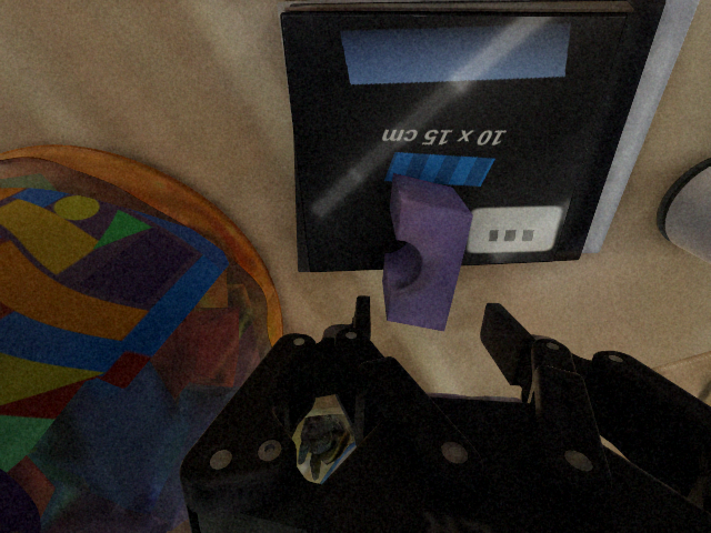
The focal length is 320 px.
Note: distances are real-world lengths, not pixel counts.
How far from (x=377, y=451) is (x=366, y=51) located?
0.516 feet

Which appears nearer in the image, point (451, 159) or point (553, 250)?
point (451, 159)

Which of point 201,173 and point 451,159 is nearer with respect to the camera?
point 451,159

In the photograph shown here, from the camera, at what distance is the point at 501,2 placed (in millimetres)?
154

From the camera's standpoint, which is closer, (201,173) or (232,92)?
(232,92)

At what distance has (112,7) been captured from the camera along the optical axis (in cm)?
18.1

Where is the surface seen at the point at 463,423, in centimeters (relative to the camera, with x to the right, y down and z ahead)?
(2.8, 4.0, 8.2)

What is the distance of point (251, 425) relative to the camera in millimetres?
76

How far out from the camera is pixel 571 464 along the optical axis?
0.213ft

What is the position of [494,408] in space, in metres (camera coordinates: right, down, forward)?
(0.039, 0.039, 0.088)

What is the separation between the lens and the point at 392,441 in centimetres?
7.6

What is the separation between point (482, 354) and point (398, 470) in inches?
10.62

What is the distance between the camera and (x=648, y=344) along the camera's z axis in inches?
11.76

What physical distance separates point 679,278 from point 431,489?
1.051 feet

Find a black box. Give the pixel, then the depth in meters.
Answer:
(499, 149), 0.171 meters

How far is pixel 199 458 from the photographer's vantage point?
6.8 cm

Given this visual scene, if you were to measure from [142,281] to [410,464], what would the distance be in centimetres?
17.0

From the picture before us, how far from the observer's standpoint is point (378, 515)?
6.0 cm

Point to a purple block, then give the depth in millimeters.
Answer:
(430, 214), 144 millimeters
